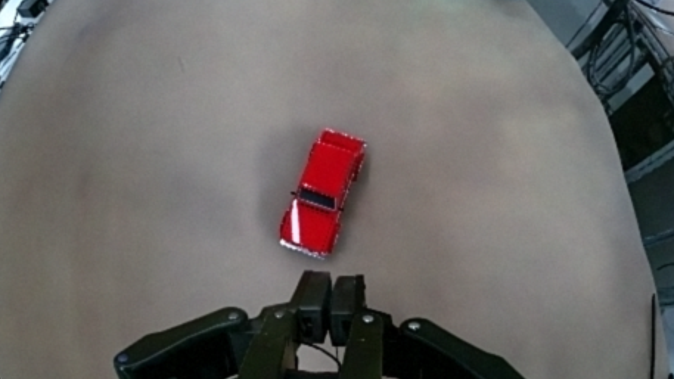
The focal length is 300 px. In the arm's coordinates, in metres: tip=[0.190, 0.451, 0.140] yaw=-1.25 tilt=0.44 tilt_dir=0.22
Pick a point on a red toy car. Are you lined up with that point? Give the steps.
Red toy car: pixel (316, 216)
Where the gripper would land: (336, 288)
Gap right in the image ≈ -0.017 m
Gap up in the image ≈ 0.056 m
Image right, in the arm's axes = (cos(yaw), sin(yaw)) = (cos(-1.25), sin(-1.25)) = (0.315, -0.949)
Image up, in the arm's axes = (-sin(yaw), cos(yaw)) = (0.949, 0.315)
Move = gap right · image right + gap up · image up = -0.017 · (0.315, -0.949) + 0.056 · (0.949, 0.315) = (0.048, 0.034) m
Target = tip + move = (0.190, 0.451) + (0.048, 0.034) = (0.238, 0.485) m
Distance to move = √(0.048² + 0.034²) = 0.059 m
Lined up (within 0.02 m)? 0.059 ≥ 0.02, so no
